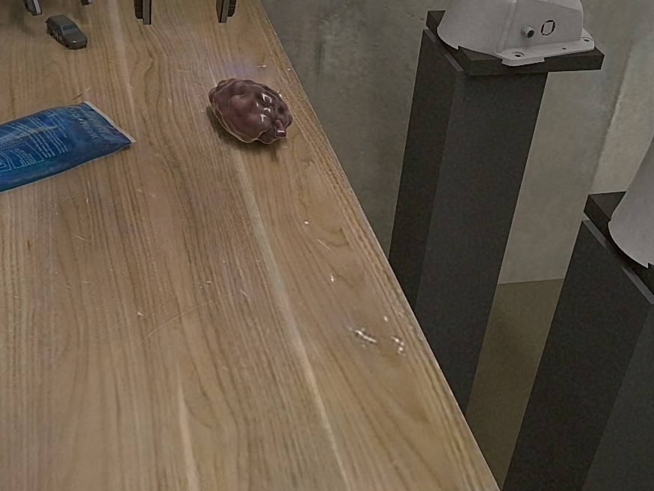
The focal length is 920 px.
quick q: the grey toy car seen at (65, 34) under 1 m from the cam? Answer yes or no. -> No.
Work out which of the purple toy grapes seen at (248, 117) and point (453, 299) is closer to the camera. -> purple toy grapes seen at (248, 117)
how far apart the grey toy car seen at (65, 34) and point (557, 333)
Measure in meters. Digits only. -> 0.7
camera distance: point (499, 213) less than point (557, 333)? Answer yes or no. -> No.
What's the depth of point (116, 288) in this frame (meters)? Digits only. -> 0.8
Depth estimate for point (614, 488), please. Measure in meters. Digits only. -> 1.0
Identify whichever of point (448, 259) and point (523, 390) lies farther from the camera. -> point (523, 390)
